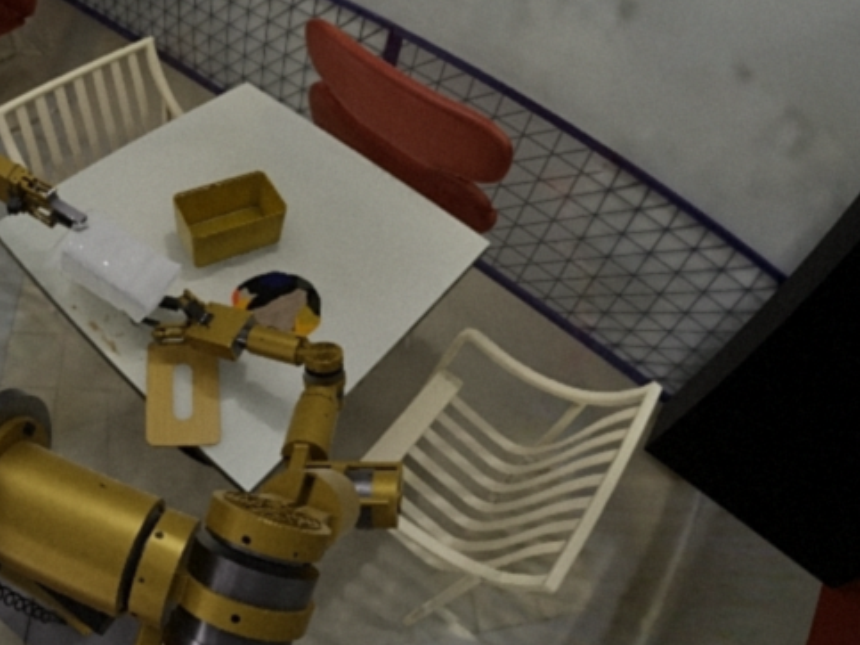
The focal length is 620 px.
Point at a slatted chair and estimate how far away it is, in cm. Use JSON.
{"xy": [426, 401], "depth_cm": 151.2}
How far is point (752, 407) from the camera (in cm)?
159.5
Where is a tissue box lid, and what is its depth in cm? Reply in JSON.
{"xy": [177, 430], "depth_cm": 100.3}
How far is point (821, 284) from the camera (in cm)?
126.2
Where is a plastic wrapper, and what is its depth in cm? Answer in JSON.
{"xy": [91, 246], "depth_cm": 100.3}
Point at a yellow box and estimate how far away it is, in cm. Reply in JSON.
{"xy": [216, 237], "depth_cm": 117.2}
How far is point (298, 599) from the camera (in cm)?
39.9
